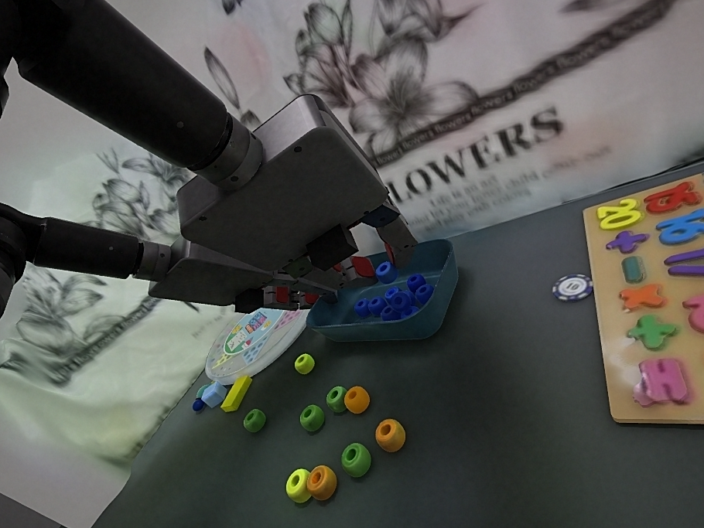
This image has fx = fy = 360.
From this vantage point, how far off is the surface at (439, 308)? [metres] 0.437 m
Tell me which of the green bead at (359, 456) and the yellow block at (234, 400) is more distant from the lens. the yellow block
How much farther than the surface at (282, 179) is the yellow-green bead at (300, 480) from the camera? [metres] 0.113 m
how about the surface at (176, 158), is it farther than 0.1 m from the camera yep
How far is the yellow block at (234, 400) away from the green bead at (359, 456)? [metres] 0.307 m
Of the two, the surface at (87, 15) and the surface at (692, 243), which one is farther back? the surface at (692, 243)
